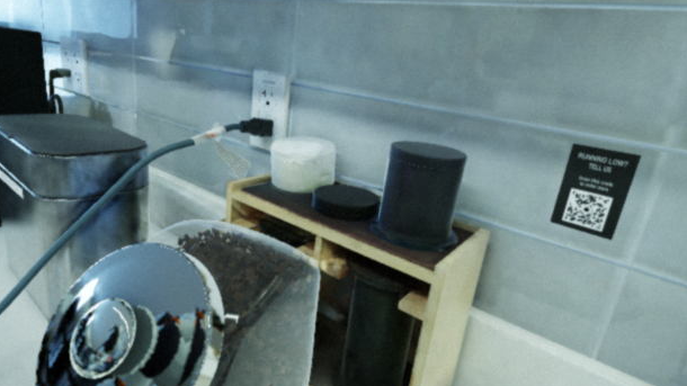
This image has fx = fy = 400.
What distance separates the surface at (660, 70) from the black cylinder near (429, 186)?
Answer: The segment joining the surface at (660, 70) and the black cylinder near (429, 186) has a length of 199 mm.
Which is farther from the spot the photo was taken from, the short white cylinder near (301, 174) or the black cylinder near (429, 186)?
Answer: Of the short white cylinder near (301, 174) and the black cylinder near (429, 186), the one with the larger depth is the short white cylinder.
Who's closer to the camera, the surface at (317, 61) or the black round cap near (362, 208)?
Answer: Of the two, the surface at (317, 61) and the black round cap near (362, 208), the one nearest the camera is the black round cap near (362, 208).
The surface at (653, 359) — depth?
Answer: Seen from the camera, the surface at (653, 359) lies at a depth of 357 mm.
